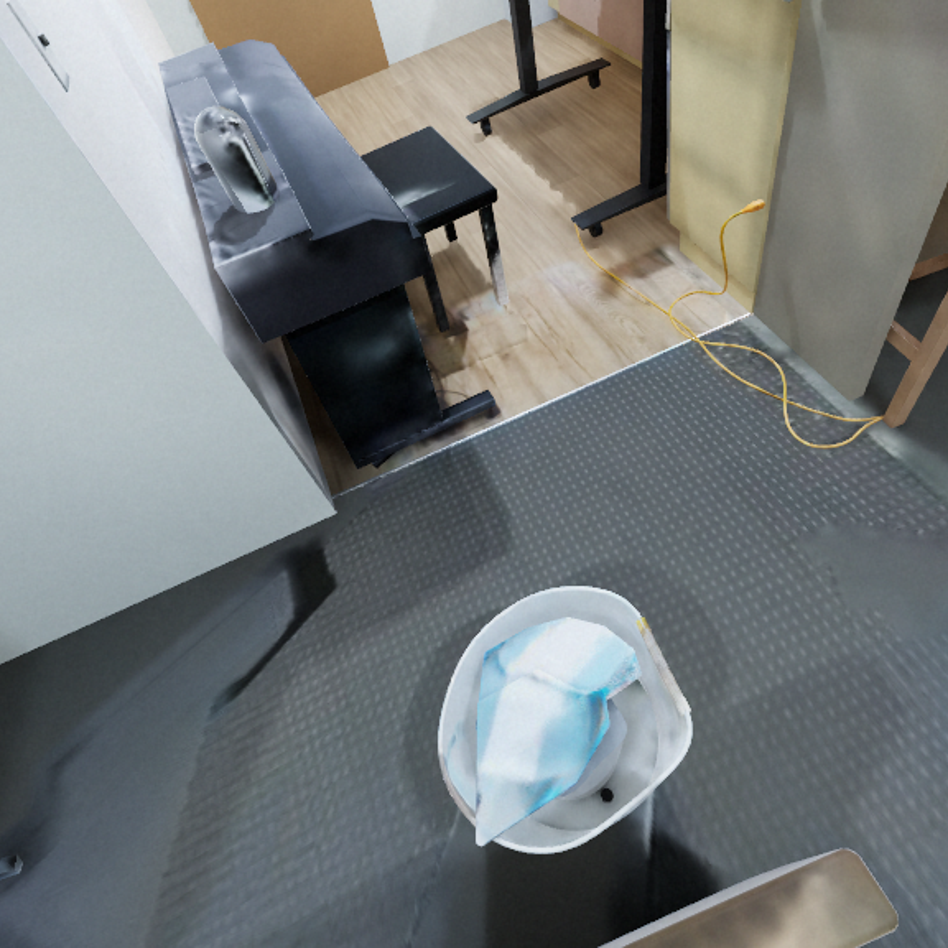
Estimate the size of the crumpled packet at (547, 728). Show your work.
True size ≈ 24.9 cm
Edges: (475, 777), (602, 692)
Size in pixels = √((602 - 475)² + (777 - 692)²) = 153 px
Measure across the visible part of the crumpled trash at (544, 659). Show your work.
True size ≈ 26.8 cm
Edges: (484, 659), (636, 659)
Size in pixels = 636 - 484 = 152 px
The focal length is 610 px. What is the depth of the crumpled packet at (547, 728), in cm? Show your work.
Depth = focal length × true size / size in pixels = 610 × 24.9 / 153 = 99.3 cm
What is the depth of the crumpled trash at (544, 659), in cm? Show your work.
Depth = focal length × true size / size in pixels = 610 × 26.8 / 152 = 107.6 cm
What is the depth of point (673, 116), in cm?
177.3
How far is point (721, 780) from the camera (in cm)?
119.4
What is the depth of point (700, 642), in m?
1.34
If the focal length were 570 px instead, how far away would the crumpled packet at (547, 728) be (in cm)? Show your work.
Depth = focal length × true size / size in pixels = 570 × 24.9 / 153 = 92.8 cm
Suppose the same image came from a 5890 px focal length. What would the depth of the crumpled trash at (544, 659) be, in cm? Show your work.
Depth = focal length × true size / size in pixels = 5890 × 26.8 / 152 = 1038.5 cm
